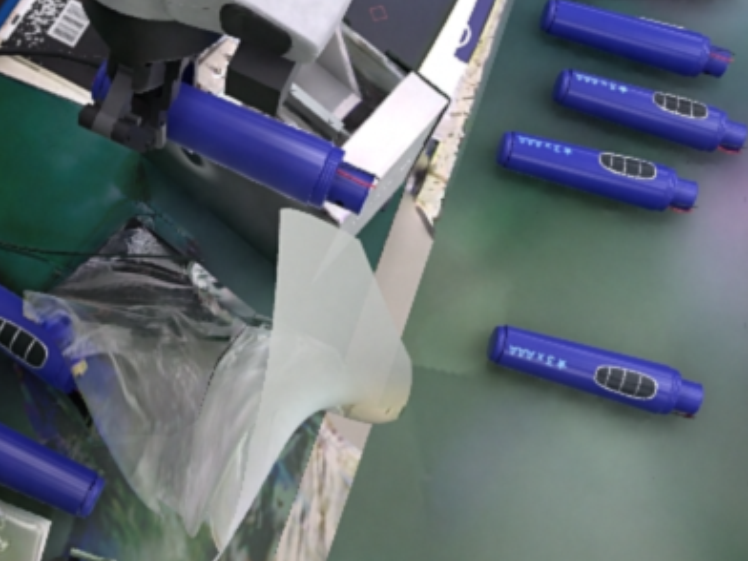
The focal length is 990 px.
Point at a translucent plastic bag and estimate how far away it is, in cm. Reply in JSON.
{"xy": [216, 466], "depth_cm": 63.7}
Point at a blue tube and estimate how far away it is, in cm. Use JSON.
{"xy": [317, 165], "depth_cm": 56.6}
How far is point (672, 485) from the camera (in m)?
0.790
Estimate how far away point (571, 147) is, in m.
0.829
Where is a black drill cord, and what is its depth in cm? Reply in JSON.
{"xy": [98, 60], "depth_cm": 76.5}
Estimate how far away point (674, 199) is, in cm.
83.9
